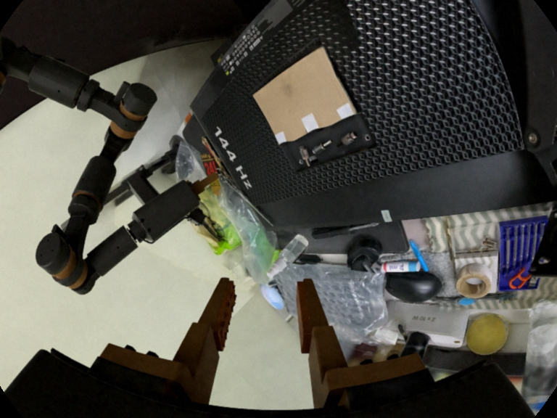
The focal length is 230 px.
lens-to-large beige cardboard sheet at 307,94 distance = 20.9 centimetres
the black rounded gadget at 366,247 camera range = 32.6 centimetres
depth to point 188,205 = 30.1 centimetres
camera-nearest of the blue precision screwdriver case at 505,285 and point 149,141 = The blue precision screwdriver case at 505,285
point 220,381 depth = 47.2 centimetres
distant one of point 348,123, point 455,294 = Point 455,294
